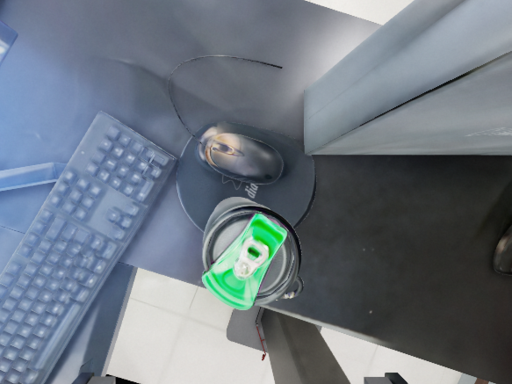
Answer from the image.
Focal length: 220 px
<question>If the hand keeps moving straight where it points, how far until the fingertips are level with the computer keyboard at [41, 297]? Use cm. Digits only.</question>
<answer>21.5</answer>
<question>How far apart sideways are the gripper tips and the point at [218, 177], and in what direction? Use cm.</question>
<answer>left 2.2</answer>
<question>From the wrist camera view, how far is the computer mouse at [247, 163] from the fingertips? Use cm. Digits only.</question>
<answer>23.2</answer>
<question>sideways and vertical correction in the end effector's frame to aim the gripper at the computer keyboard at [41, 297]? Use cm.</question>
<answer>left 26.3 / down 8.3</answer>
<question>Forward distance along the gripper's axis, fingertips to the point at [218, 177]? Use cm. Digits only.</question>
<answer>24.0</answer>
